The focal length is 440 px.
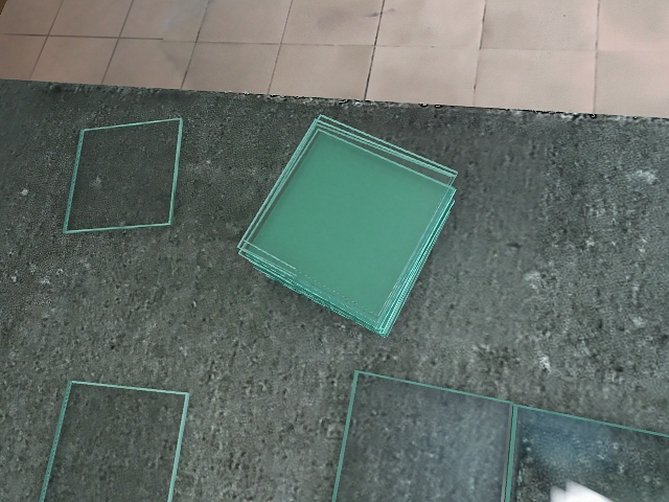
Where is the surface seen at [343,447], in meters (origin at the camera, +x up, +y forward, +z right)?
(-0.128, 0.288, 0.006)

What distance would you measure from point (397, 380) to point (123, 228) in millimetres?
252

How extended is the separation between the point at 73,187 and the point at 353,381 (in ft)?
0.969

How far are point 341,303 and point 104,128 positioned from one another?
0.293 metres

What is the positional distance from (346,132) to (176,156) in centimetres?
16.9

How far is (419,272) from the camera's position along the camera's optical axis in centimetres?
31.1

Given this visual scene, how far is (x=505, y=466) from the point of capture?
26.8 centimetres

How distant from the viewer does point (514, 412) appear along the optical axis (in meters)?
0.276

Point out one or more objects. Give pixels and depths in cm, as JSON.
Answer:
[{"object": "stacked glass squares", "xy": [332, 236], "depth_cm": 26.9}]

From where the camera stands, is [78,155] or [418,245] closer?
[418,245]

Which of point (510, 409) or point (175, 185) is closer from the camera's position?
point (510, 409)

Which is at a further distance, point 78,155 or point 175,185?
point 78,155

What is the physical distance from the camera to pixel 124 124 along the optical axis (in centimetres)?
39.8

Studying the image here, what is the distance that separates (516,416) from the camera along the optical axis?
275mm

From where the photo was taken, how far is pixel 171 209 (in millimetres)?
364

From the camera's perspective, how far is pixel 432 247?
314 millimetres

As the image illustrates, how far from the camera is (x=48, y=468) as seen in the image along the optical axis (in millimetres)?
320

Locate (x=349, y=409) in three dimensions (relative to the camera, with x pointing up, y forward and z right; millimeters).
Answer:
(-105, 294, 10)
